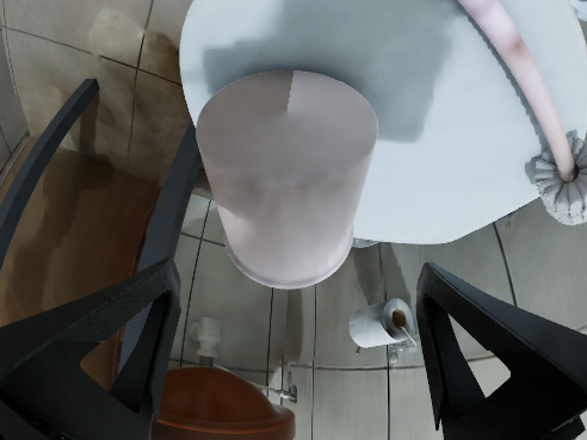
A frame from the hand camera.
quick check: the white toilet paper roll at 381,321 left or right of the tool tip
right
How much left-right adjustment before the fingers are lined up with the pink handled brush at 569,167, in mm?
230 mm right
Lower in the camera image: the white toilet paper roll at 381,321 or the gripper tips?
the white toilet paper roll at 381,321
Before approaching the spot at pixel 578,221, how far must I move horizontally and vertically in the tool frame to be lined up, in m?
0.26 m right, then 0.03 m down
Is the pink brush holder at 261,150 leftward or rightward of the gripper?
left
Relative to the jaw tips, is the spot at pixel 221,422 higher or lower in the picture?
lower
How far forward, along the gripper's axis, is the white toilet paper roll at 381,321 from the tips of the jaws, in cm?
approx. 23 cm
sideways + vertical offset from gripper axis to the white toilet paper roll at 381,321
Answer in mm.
144 mm right, then 357 mm down
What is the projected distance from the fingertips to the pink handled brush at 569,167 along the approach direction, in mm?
approx. 76 mm
